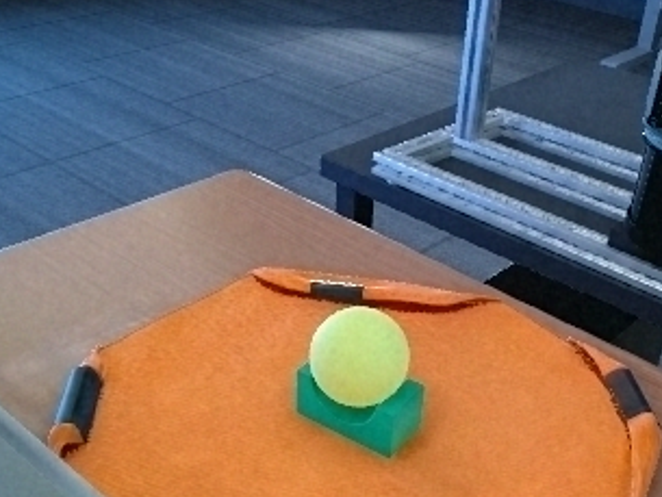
deeper object, the spot at 480,1 vs the spot at 189,322 = spot at 480,1
depth of the spot at 215,491 (inches) = 16
proximity winner the spot at 255,315 vs the spot at 341,174 = spot at 255,315
the spot at 628,361 observed depth (inches) = 20
camera depth of the spot at 157,406 (inches) = 18
spatial distance the spot at 480,1 to the spot at 341,174 (inches) = 8
